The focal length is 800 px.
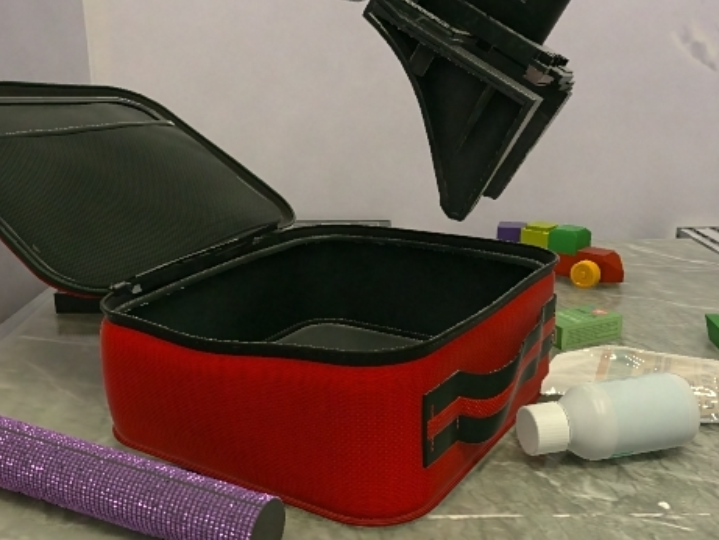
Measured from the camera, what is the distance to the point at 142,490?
0.38m

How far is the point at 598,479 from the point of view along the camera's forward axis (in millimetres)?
451

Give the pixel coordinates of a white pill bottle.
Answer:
(609, 415)

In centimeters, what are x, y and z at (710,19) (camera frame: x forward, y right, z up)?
(99.4, 43.0, 30.7)

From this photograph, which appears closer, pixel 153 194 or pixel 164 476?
pixel 164 476

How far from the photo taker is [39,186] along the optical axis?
1.803ft

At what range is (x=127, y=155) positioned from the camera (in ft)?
2.08

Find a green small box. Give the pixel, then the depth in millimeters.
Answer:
(568, 325), 639 millimeters

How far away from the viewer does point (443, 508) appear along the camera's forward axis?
16.70 inches

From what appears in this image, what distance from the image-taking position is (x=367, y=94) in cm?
101.4

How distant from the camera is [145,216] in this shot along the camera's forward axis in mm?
581

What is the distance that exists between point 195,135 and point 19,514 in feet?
1.34

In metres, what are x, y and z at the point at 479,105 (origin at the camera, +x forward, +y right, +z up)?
(0.405, 0.060, 0.083)

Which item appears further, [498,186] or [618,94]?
[618,94]

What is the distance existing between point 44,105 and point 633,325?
1.740ft

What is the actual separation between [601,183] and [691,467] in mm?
639

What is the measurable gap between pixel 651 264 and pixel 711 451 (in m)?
0.43

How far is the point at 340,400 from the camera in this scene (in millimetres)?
388

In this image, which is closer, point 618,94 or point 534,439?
point 534,439
